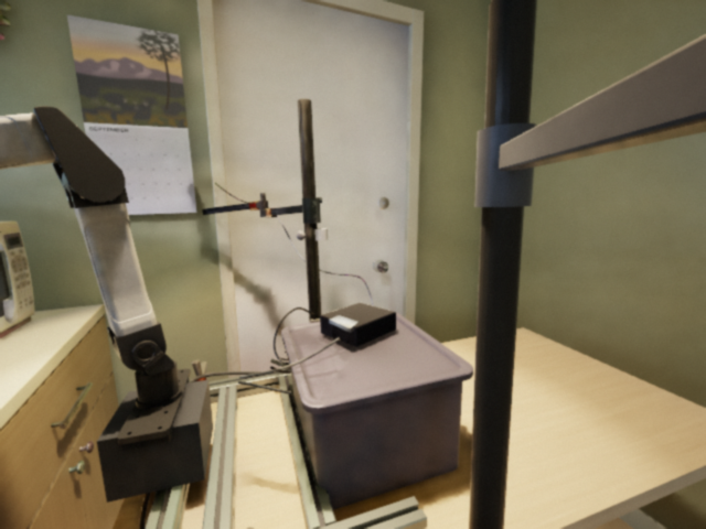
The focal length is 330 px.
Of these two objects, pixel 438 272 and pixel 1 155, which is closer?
pixel 1 155

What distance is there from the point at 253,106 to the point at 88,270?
0.837 m

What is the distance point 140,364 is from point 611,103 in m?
0.616

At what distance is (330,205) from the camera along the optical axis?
147.5 cm

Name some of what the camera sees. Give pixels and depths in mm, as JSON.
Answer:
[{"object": "power brick", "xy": [378, 322], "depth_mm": 702}, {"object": "drawer", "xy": [57, 419], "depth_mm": 775}]

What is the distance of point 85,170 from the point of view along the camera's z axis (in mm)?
436

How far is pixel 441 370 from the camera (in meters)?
0.577

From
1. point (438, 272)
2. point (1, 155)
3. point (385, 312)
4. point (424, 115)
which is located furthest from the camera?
point (438, 272)

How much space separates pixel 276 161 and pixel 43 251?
2.764ft

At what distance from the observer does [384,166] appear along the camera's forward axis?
155.0 cm

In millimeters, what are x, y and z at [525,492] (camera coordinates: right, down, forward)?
(291, 384, 558)

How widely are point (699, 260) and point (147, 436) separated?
61.92 inches

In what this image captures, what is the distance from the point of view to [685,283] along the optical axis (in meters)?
1.116

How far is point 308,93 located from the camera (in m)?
1.357

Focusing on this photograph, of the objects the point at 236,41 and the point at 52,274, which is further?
the point at 236,41

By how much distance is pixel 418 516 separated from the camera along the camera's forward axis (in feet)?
1.569

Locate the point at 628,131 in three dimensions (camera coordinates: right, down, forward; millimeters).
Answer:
(95, -46, 114)

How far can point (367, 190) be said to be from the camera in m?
1.536
